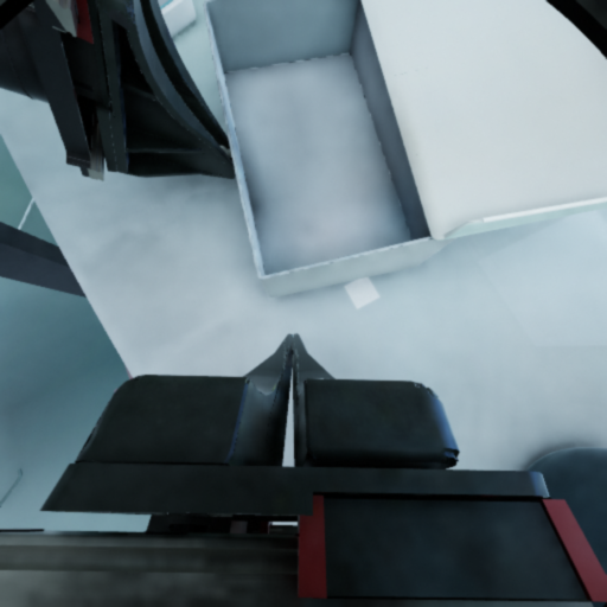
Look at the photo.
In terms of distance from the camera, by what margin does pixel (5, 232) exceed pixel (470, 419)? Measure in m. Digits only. 0.14
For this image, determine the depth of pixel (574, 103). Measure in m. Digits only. 0.15
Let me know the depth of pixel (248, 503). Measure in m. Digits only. 0.03
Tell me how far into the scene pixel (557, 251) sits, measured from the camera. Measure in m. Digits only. 0.22
